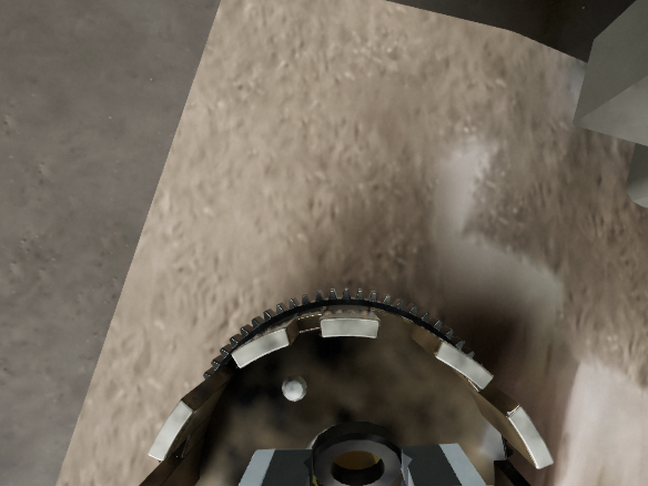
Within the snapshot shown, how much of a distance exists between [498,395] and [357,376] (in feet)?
0.138

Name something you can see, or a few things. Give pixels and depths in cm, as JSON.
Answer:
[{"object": "dark washer", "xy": [355, 439], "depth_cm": 6.9}]

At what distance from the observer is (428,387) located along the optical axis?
0.317 ft

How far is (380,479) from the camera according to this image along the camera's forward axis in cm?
7.4

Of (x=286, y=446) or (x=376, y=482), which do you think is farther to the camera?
(x=286, y=446)

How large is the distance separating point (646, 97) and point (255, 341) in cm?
15.6

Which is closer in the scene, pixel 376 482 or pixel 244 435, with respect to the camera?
pixel 376 482

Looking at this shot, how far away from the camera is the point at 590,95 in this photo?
4.68 inches

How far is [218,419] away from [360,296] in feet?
0.208

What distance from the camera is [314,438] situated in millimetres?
96

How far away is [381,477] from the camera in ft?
0.242

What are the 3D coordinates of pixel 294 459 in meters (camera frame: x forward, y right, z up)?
(0.069, -0.007, -0.051)

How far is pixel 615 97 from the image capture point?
0.345 feet

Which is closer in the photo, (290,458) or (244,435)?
(290,458)

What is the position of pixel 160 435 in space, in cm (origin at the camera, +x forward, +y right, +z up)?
(7.3, -4.0, -4.7)

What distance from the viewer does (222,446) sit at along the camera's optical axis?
3.88 inches

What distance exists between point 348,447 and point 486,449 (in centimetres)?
5.6

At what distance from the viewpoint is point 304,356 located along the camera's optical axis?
10.0 centimetres
